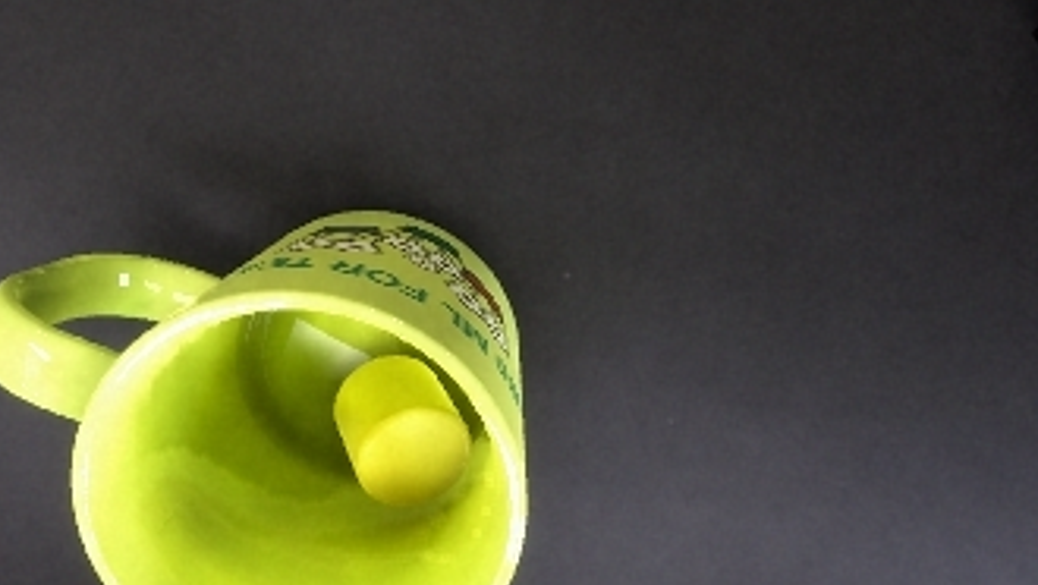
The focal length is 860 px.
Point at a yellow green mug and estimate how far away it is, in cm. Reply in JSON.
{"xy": [312, 580], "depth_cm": 20.4}
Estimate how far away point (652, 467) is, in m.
0.268
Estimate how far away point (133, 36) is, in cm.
22.8
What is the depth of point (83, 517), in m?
0.163
